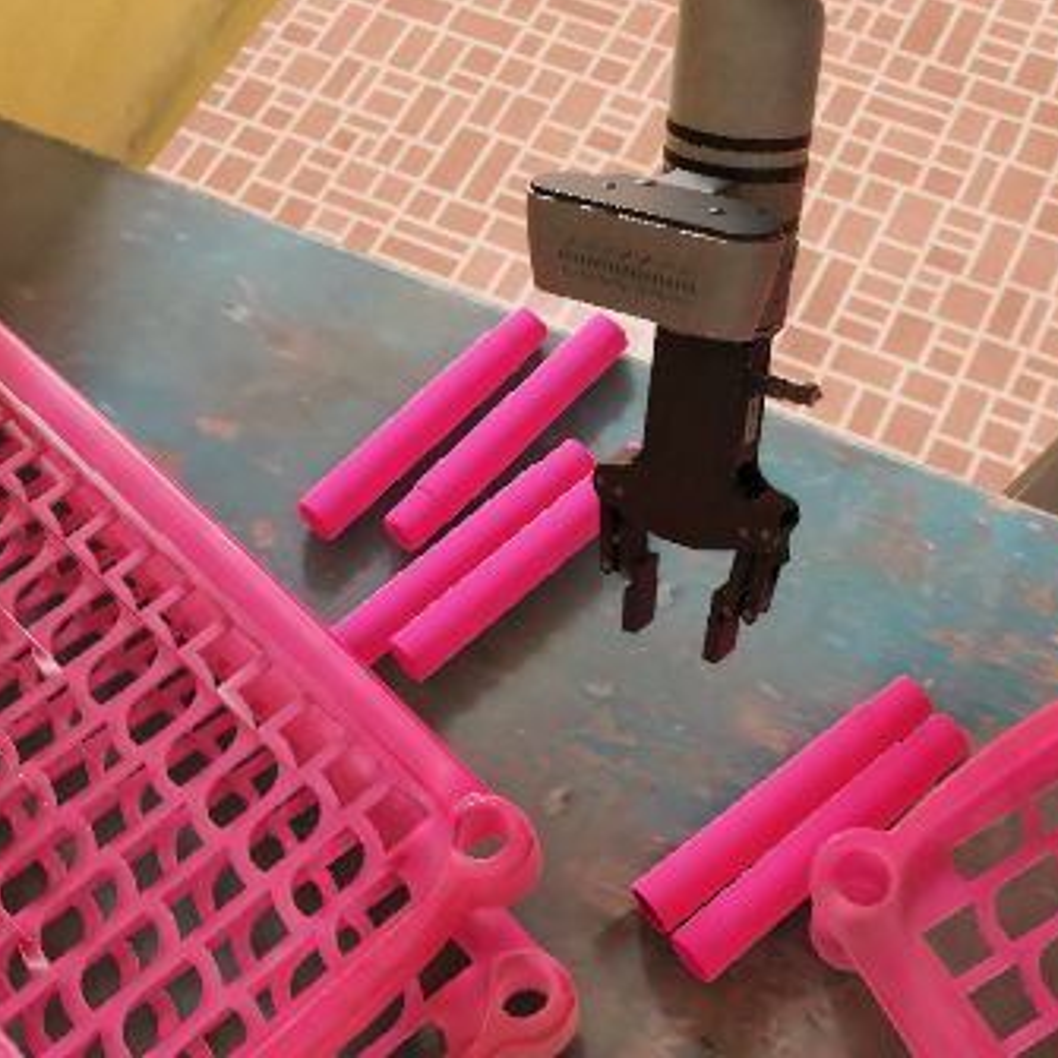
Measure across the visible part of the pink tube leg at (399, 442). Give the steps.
Actual size ~ 16.8 cm
Opposite edges: (309, 525), (538, 316)
Size in the image = sqrt((538 - 309)**2 + (525 - 316)**2) = 310 px
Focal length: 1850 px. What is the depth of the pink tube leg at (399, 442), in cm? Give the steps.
Depth = focal length * actual size / size in the image = 1850 * 16.8 / 310 = 100.3 cm
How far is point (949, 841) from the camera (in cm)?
79.4
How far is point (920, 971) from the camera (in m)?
0.76
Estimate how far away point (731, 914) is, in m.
0.83
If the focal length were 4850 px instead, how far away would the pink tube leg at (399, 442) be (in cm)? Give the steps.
Depth = focal length * actual size / size in the image = 4850 * 16.8 / 310 = 262.8 cm
